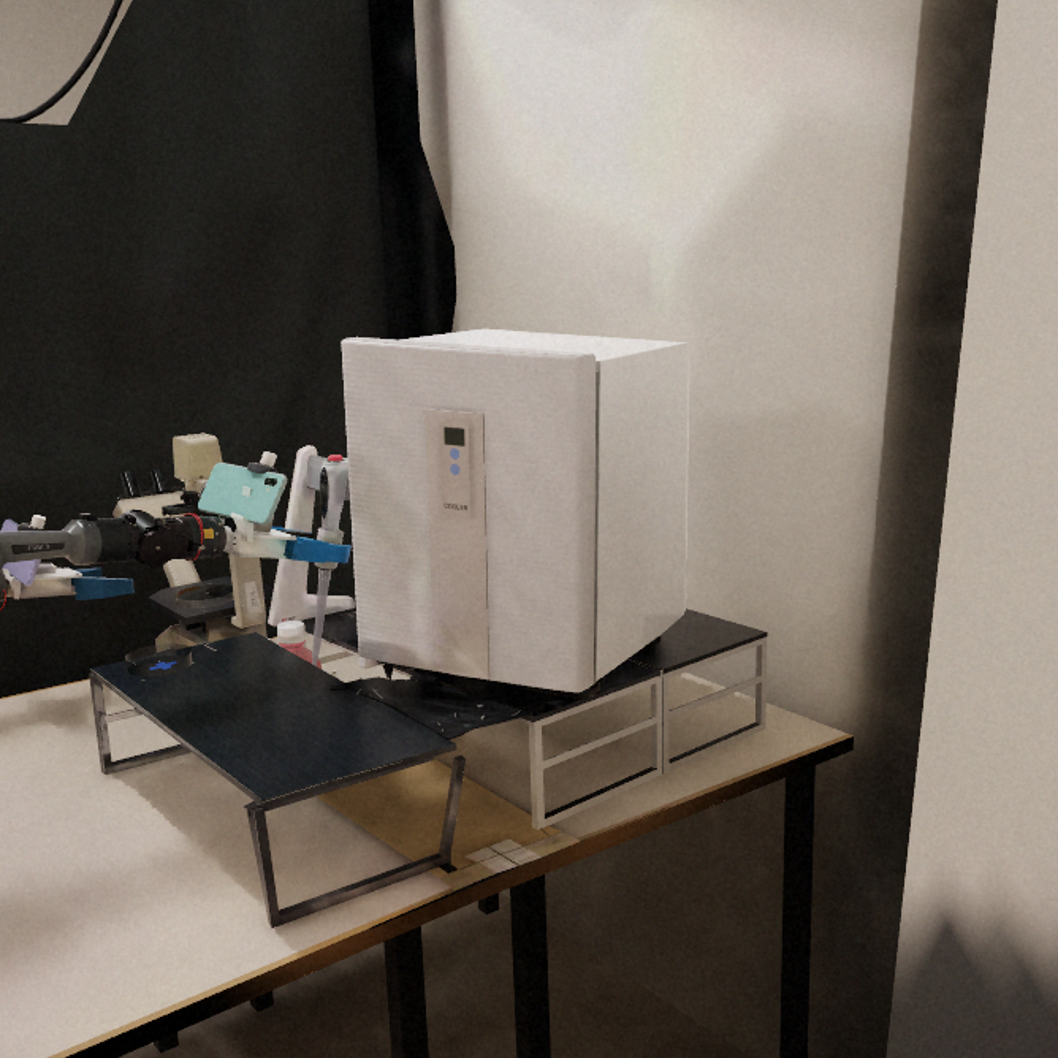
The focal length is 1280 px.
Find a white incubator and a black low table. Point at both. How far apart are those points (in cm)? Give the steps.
White incubator: pixel (512, 439), depth ≈ 160.0 cm
Black low table: pixel (328, 745), depth ≈ 159.6 cm
Difference in the image plane ≈ 44.4 cm
Depth difference = 160.0 - 159.6 = 0.4 cm
Distance = sqrt(difference in the image plane^2 + depth difference^2) = sqrt(44.4^2 + 0.4^2) = 44.4 cm
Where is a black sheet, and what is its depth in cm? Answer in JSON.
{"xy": [431, 704], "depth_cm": 172.3}
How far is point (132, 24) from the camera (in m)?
2.23
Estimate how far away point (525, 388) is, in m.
1.58
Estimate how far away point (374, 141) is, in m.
2.53
